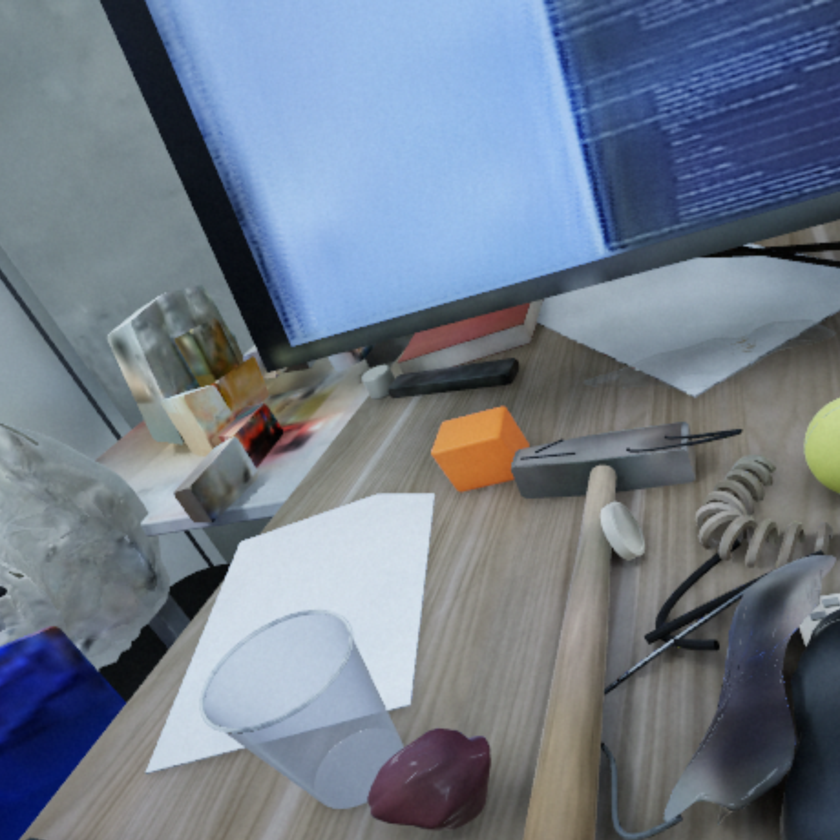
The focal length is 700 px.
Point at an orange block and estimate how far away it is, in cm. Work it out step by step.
Position in the image: (459, 448)
Opposite edges: (436, 460), (525, 438)
Size in the image = √((525 − 436)² + (460 − 438)²) = 92 px
Actual size ≈ 9.0 cm
Distance = focal length × actual size ÷ size in the image = 700 × 9.0 ÷ 92 = 68.5 cm
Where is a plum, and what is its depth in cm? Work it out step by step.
Position in the image: (442, 798)
Opposite edges: (380, 768), (487, 788)
Size in the image = √((487 − 380)² + (788 − 768)²) = 109 px
Actual size ≈ 5.6 cm
Distance = focal length × actual size ÷ size in the image = 700 × 5.6 ÷ 109 = 36.0 cm
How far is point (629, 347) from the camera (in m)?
0.793
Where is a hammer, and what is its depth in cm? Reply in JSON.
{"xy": [574, 687], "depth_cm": 38.1}
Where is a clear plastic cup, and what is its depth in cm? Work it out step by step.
Position in the image: (329, 751)
Opposite edges: (269, 764), (354, 640)
Size in the image = √((354 − 269)² + (764 − 640)²) = 150 px
Actual size ≈ 7.9 cm
Distance = focal length × actual size ÷ size in the image = 700 × 7.9 ÷ 150 = 36.9 cm
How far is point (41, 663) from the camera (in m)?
0.793
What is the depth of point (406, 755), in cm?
36.0
